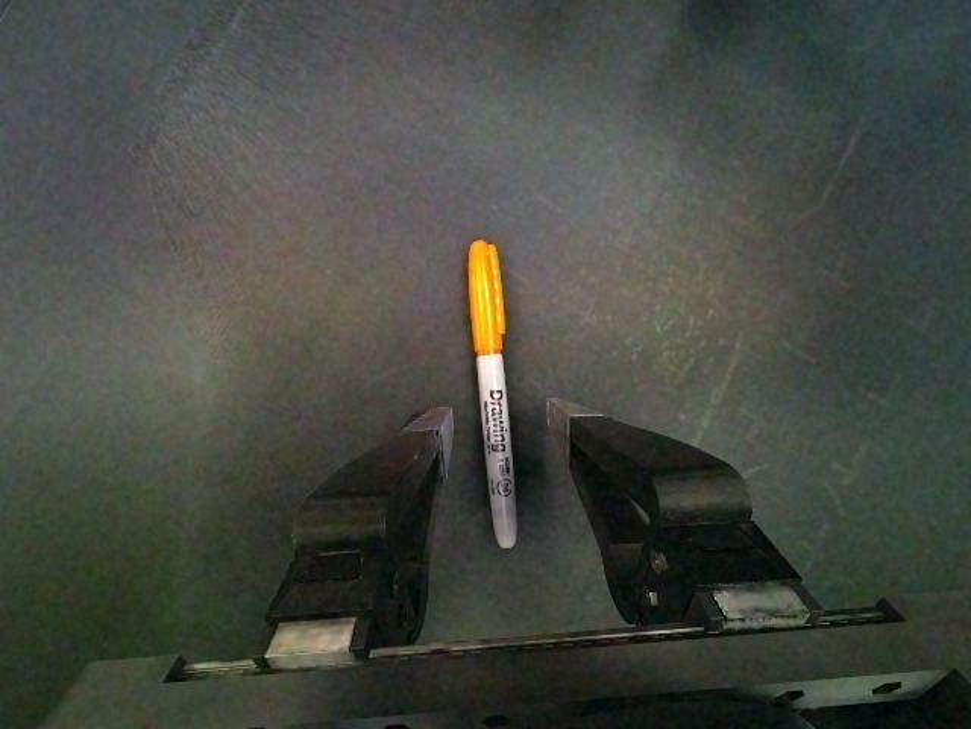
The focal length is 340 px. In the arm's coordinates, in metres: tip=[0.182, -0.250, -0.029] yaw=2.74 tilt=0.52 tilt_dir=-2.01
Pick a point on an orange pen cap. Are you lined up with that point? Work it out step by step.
Orange pen cap: pixel (489, 271)
Spot straight below the gripper: (497, 406)
Gap right in the image ~ 0.000 m
Gap up in the image ~ 0.062 m
Image right, in the arm's axes = (cos(yaw), sin(yaw)) = (cos(2.74), sin(2.74)) = (-0.920, 0.391)
Image up, in the arm's axes = (-sin(yaw), cos(yaw)) = (-0.391, -0.920)
Move = gap right * image right + gap up * image up = 0.000 * (-0.920, 0.391) + 0.062 * (-0.391, -0.920) = (-0.024, -0.057) m
New position = tip + move = (0.182, -0.250) + (-0.024, -0.057) = (0.158, -0.307) m
Distance to move = sqrt((-0.024)**2 + (-0.057)**2) = 0.062 m
Lined up (within 0.02 m)? 0.062 >= 0.02, so no
